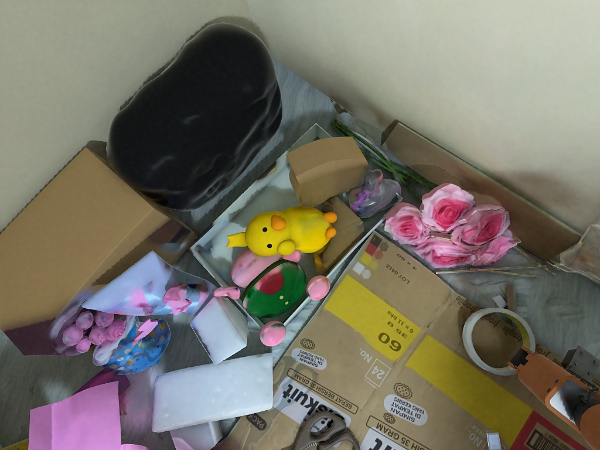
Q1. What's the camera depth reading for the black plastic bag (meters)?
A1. 0.504

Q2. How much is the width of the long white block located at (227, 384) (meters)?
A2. 0.083

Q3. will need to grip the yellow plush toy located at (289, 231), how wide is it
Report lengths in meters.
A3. 0.070

